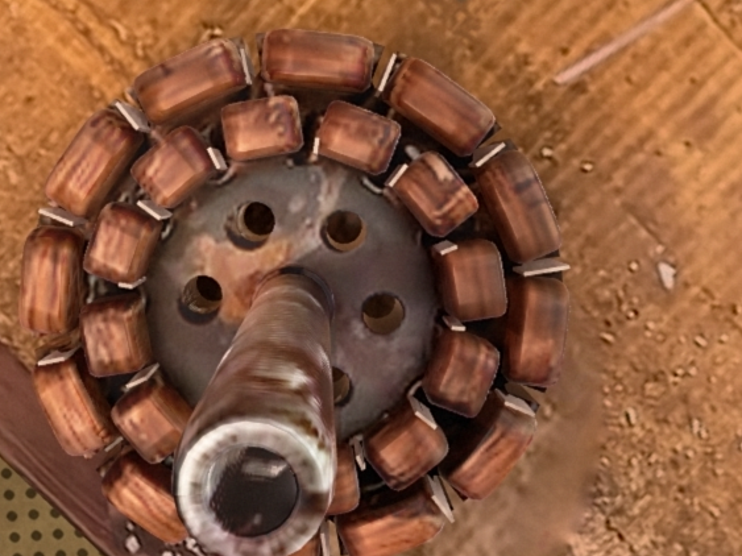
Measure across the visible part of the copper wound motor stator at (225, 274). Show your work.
Actual span ≈ 12.6 cm
Endpoints: (50, 208), (522, 387)
Span in pixels = sqrt((522 - 50)^2 + (387 - 208)^2) = 505 px
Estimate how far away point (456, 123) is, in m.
0.139
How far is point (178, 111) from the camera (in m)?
0.142
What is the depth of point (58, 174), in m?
0.142
